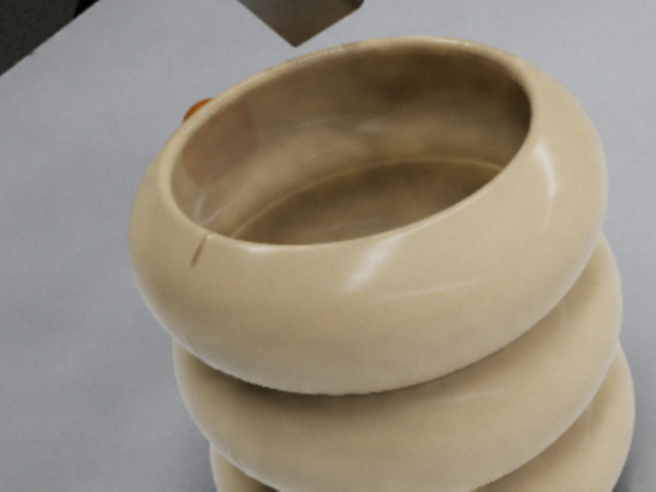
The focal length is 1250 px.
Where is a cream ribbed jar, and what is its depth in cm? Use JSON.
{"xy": [453, 326], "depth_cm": 23.0}
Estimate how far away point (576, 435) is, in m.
0.273
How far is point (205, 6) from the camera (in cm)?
59.1
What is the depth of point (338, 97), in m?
0.318
